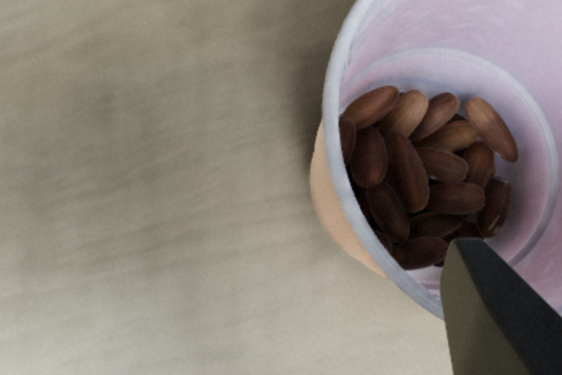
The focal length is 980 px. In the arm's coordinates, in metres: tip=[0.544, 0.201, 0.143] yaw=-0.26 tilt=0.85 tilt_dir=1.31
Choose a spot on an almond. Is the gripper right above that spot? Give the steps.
Almond: at (493, 123)
Going straight down, the gripper lands at: (140, 274)
Offset right in the image: about 0.107 m
Offset up in the image: about 0.046 m
Image right, in the arm's axes = (cos(yaw), sin(yaw)) = (cos(-0.26), sin(-0.26)) = (0.966, -0.257)
Image up, in the arm's axes = (-sin(yaw), cos(yaw)) = (0.257, 0.966)
Move = offset right * image right + offset up * image up = 0.107 * (0.966, -0.257) + 0.046 * (0.257, 0.966) = (0.115, 0.017) m
New position = tip + move = (0.544, 0.201) + (0.115, 0.017) = (0.659, 0.218) m
Distance to move = sqrt(0.115^2 + 0.017^2) = 0.116 m
Lined up (within 0.02 m)? 0.116 >= 0.02, so no
